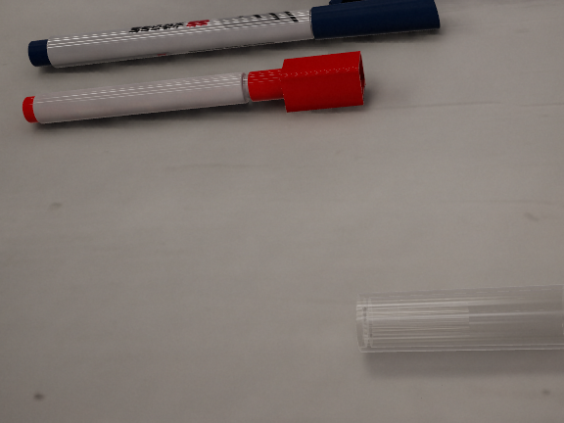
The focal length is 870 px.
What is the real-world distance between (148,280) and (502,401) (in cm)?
8.7

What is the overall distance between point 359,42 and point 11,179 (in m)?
0.120

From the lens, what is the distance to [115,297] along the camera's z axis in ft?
0.654

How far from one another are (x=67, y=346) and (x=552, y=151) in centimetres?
12.7

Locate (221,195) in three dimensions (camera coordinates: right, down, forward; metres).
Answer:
(-0.016, -0.004, 0.227)

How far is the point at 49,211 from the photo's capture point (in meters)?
0.234

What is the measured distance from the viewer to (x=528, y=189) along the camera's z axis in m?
0.207

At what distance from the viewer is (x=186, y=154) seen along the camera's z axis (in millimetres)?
247

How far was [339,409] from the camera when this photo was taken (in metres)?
0.161

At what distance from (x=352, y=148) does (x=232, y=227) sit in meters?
0.043

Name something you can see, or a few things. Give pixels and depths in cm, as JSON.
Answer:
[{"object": "clear pen cap", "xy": [483, 322], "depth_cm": 15.9}, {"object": "plain white pen", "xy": [170, 93], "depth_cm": 26.0}, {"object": "red pen cap", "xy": [312, 82], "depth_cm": 24.9}]

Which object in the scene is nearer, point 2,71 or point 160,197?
point 160,197

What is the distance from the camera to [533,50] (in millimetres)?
264

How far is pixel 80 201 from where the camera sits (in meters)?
0.236

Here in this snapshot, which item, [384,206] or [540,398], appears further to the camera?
[384,206]

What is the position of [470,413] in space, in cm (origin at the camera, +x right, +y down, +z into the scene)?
(3.4, 3.6, 15.5)

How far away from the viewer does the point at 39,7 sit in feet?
1.200

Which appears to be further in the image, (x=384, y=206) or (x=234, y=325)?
(x=384, y=206)
